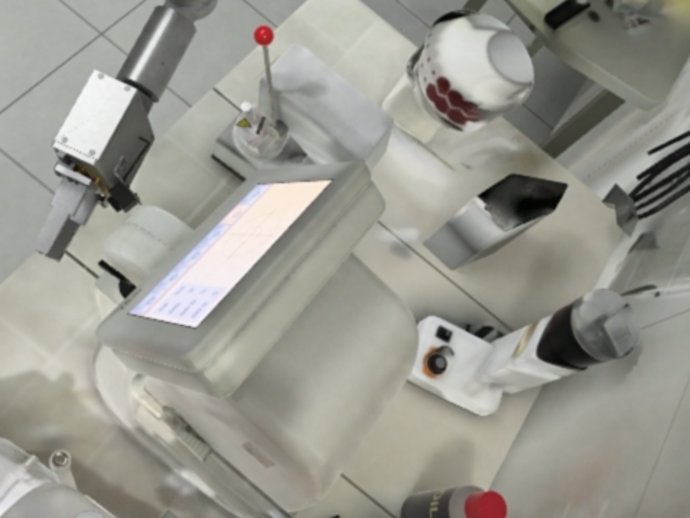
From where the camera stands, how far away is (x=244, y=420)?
544 millimetres

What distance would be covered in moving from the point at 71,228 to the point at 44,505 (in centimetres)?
27.4

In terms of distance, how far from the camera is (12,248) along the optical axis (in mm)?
1727

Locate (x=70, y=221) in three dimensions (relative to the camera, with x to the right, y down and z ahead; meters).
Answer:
(-0.276, -0.038, 0.749)

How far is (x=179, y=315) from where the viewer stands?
1.635 ft

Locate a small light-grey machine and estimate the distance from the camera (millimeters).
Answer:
(332, 108), 839 millimeters

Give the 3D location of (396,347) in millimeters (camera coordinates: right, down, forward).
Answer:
(41, 70, 595)

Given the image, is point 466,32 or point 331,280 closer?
point 331,280

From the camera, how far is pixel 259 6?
2.201 meters

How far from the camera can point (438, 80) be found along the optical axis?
0.919 meters

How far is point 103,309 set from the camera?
76.7 centimetres

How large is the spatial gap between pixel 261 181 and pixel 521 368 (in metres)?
0.437

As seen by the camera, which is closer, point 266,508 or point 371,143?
point 266,508

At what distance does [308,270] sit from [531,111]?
6.777 feet

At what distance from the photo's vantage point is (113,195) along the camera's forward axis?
72.9 centimetres

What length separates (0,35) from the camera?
1.898 meters

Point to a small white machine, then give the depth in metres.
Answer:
(474,380), 0.956 metres

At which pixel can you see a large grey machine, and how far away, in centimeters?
(257,308), 48.2 centimeters

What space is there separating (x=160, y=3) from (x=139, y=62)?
148.4cm

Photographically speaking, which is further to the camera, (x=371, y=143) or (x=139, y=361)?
(x=371, y=143)
